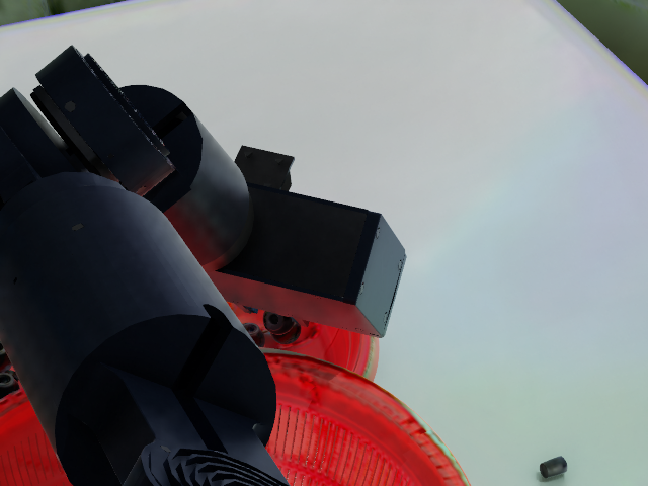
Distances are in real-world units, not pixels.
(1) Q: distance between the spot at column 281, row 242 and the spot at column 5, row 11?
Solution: about 85.4 cm
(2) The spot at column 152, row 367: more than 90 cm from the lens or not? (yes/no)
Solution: no
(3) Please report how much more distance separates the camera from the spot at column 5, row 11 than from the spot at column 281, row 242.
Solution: about 80.1 cm
